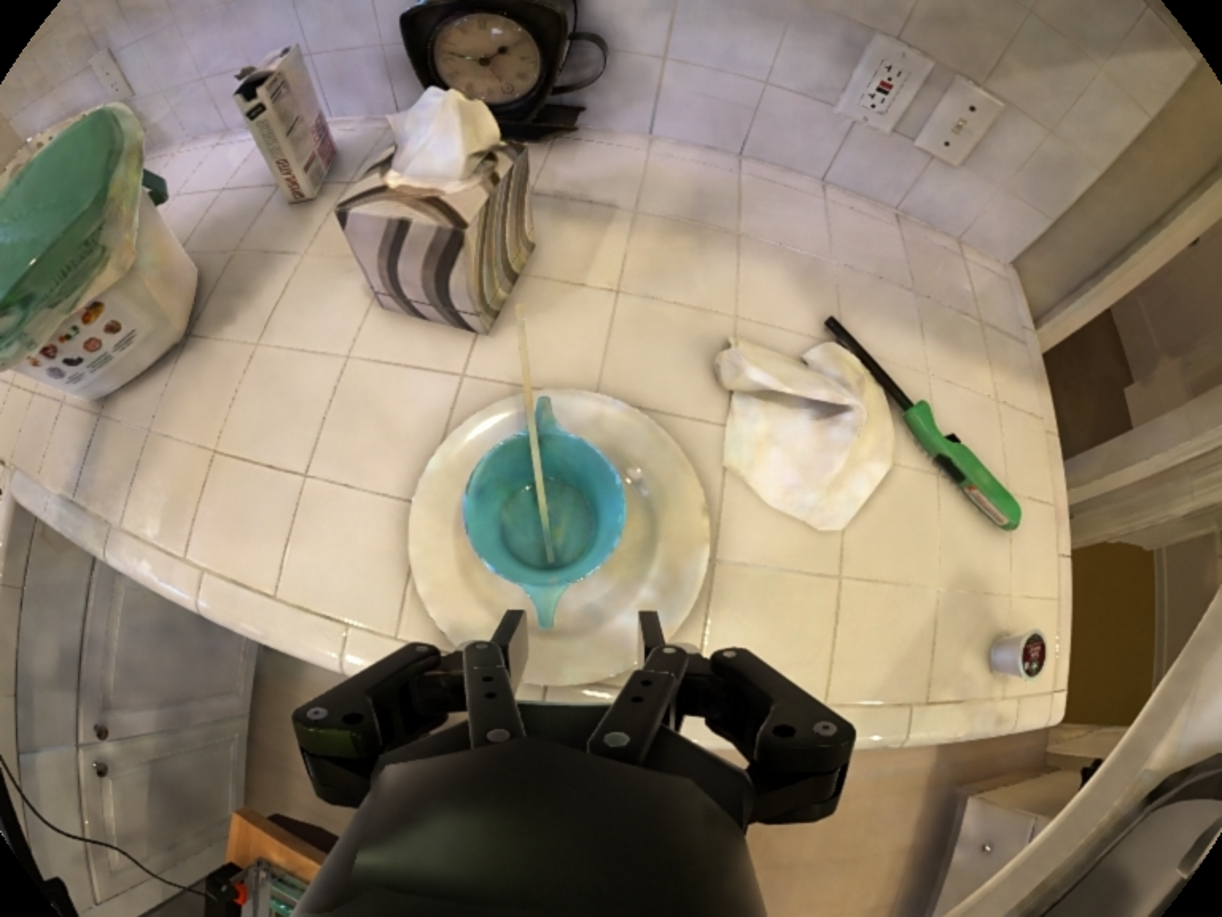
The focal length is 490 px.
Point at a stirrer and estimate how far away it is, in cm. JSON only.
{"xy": [548, 548], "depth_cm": 32.5}
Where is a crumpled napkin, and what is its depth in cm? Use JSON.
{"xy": [802, 424], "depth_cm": 39.4}
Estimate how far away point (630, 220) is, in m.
0.46
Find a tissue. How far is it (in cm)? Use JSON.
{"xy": [452, 121], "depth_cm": 26.4}
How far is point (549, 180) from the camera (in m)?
0.47
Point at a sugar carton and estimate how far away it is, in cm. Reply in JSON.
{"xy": [287, 117], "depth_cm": 34.4}
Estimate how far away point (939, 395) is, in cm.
43.4
